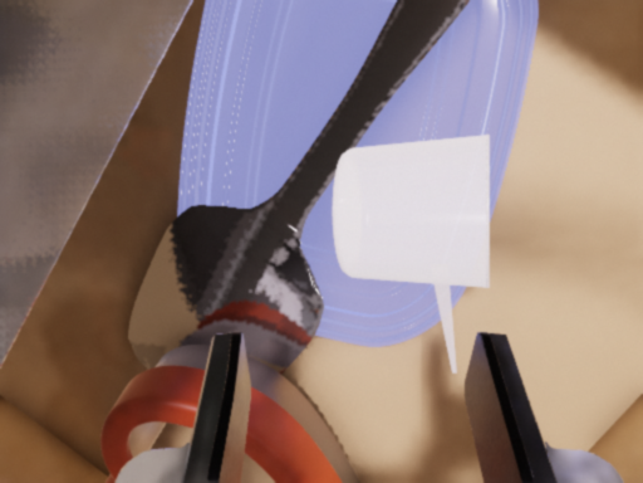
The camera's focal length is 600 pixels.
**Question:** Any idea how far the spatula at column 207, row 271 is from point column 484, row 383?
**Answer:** About 13.1 cm

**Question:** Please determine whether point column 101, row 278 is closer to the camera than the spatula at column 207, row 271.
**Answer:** No

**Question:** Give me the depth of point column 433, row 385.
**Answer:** About 23.9 cm

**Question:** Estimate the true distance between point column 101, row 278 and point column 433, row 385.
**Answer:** About 15.0 cm

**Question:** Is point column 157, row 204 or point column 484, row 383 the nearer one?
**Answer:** Point column 484, row 383

